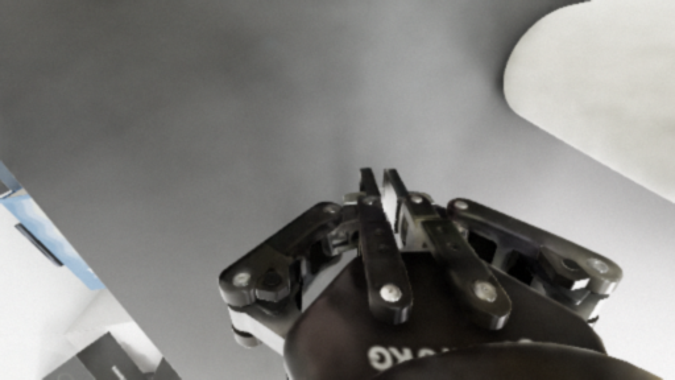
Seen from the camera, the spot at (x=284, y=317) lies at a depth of 8 centimeters.
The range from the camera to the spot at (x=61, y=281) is 61 centimeters.
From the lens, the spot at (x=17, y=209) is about 47 centimeters away.
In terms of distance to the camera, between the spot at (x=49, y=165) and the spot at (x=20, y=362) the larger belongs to the spot at (x=20, y=362).
